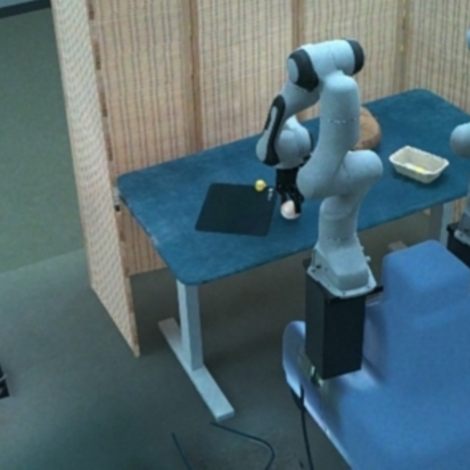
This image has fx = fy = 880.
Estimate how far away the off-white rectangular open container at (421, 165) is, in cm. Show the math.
Actual size: about 17.9 cm
Opposite edges: (393, 154), (440, 173)
Apparent size = sqrt((440 - 393)^2 + (173 - 154)^2) = 51 px
Depth = focal length * actual size / apparent size = 880 * 17.9 / 51 = 308.9 cm
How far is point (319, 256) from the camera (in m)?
2.665
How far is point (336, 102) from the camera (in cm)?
237.5
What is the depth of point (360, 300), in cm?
273.6
